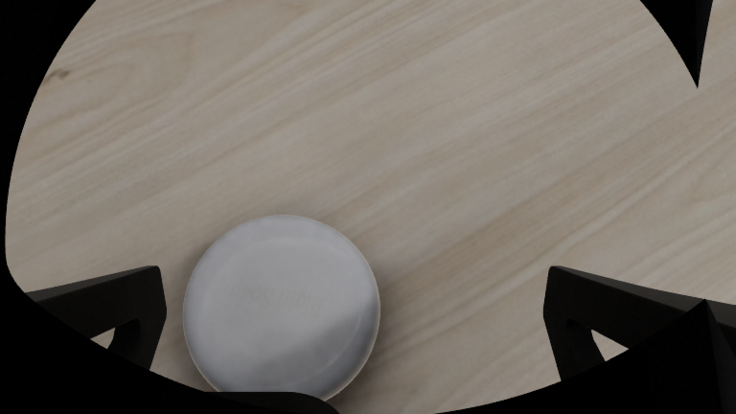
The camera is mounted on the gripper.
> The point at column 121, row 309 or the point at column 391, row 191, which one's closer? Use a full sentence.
From the camera's viewpoint, the closer of the point at column 391, row 191 and the point at column 121, row 309 is the point at column 121, row 309.
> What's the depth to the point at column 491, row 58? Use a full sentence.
Seen from the camera, the point at column 491, row 58 lies at a depth of 24.8 centimetres.
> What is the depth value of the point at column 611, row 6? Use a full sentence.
In camera coordinates, the point at column 611, row 6 has a depth of 26.0 centimetres.
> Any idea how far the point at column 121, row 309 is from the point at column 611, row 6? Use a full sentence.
The Euclidean distance from the point at column 121, row 309 to the point at column 611, row 6 measures 25.3 centimetres.
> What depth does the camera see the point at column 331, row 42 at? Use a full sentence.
The distance between the camera and the point at column 331, row 42 comes out to 24.9 centimetres.
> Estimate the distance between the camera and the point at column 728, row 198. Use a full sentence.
The point at column 728, row 198 lies at roughly 22.9 centimetres from the camera.
